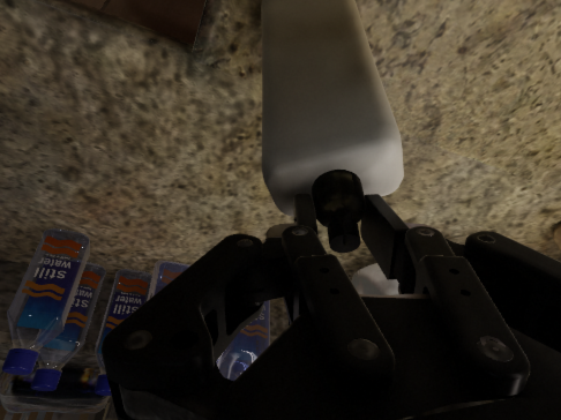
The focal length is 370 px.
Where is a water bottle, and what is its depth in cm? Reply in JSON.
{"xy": [45, 283], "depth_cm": 46.1}
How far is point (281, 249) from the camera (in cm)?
12.6
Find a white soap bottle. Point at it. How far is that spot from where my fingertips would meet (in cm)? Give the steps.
Where the fingertips would meet: pixel (336, 213), depth ≈ 17.2 cm
White soap bottle: pixel (329, 117), depth ≈ 17.0 cm
Forward = object depth − fingertip depth = 17.0 − 17.2 = -0.2 cm
Right of the fingertips ≈ -0.3 cm
Down from the fingertips ≈ -4.5 cm
Total distance = √(forward² + right² + down²) = √((-0.2)² + (-0.3)² + (-4.5)²) = 4.5 cm
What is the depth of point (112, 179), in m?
0.435
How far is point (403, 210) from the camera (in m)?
0.484
